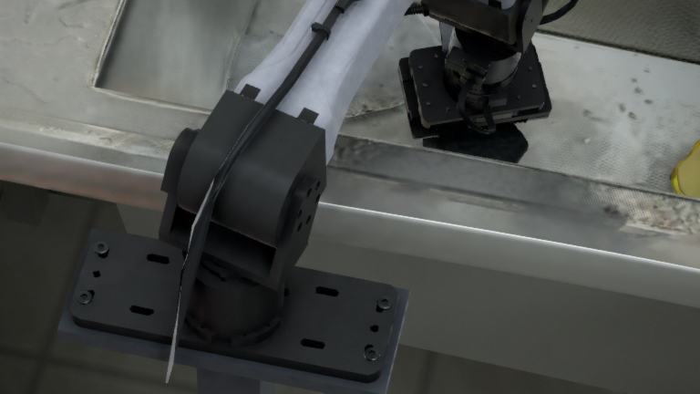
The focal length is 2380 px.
**Can you tell how far point (588, 34) is from the camera in metres? Format: JSON**
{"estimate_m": 2.14}

**Can you tell how far point (252, 349) is from the camera in metres? Format: JSON**
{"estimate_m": 1.48}

**Can you tell how far point (612, 316) is from the camera in metres? Format: JSON**
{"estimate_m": 1.79}

**Can you tell how far point (355, 355) is from the camera in metres? Format: JSON**
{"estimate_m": 1.48}

**Can you tell how far point (303, 30) is from the camera in metres? Format: JSON**
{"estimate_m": 1.46}

